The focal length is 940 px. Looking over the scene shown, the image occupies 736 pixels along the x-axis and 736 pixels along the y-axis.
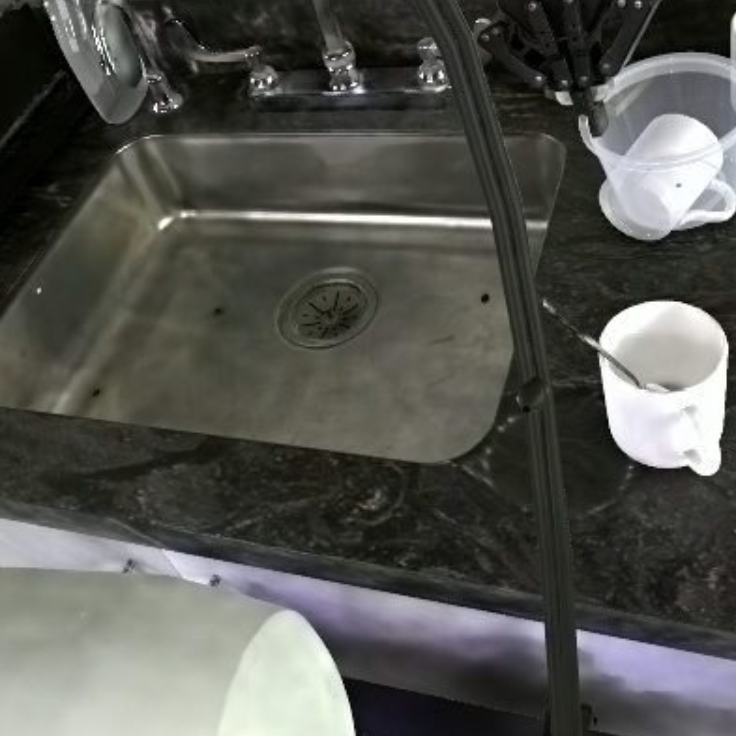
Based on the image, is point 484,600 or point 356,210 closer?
point 484,600

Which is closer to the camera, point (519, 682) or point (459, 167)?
point (519, 682)

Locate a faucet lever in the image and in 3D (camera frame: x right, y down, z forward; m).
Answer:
(186,40), at (-0.204, -0.367, 1.032)

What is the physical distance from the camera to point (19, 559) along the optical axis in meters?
0.92

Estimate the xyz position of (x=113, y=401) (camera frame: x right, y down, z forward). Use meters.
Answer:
(-0.272, 0.035, 1.013)

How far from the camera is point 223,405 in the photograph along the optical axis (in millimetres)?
973

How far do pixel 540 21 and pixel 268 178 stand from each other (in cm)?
52.2

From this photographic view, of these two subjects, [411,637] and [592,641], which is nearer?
[592,641]

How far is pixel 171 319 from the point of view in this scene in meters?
1.07

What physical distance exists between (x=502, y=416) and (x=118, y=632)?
1.526ft

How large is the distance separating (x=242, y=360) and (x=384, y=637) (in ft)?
1.17

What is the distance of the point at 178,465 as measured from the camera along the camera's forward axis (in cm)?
75.2

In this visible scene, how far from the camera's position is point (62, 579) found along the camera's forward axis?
11.93 inches

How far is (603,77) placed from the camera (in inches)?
24.49

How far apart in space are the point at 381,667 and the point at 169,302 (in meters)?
0.49

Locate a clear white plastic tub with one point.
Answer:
[705,118]

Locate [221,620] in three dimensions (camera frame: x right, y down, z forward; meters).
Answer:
(-0.042, 0.073, 0.279)

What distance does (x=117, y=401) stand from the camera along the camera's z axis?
101.2 centimetres

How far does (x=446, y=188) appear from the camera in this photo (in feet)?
3.29
